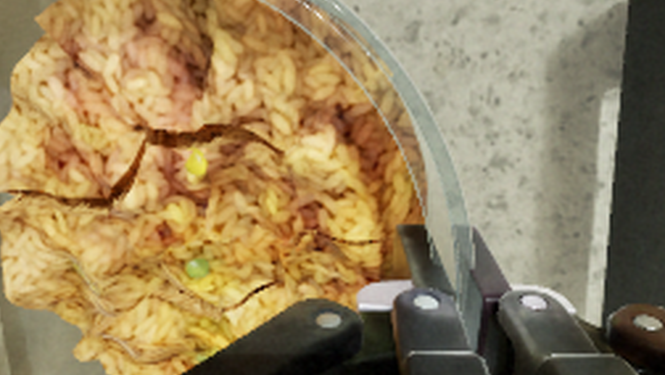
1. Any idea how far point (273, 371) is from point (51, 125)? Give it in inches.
4.5 in.
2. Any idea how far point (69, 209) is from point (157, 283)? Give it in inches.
1.3 in.
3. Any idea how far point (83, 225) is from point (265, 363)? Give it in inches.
4.1 in.
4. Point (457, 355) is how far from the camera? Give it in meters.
0.103 m.
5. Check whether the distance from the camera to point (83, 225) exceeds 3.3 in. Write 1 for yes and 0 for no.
1
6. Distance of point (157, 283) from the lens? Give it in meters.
0.205 m.
